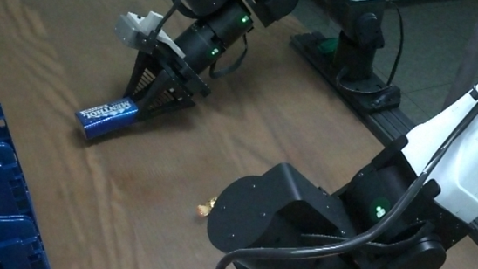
the blue pack at (119, 112) physical width = 3.8 cm
the blue pack at (119, 112) camera distance = 77.5 cm
length estimate for the blue pack at (119, 112) = 8.0 cm
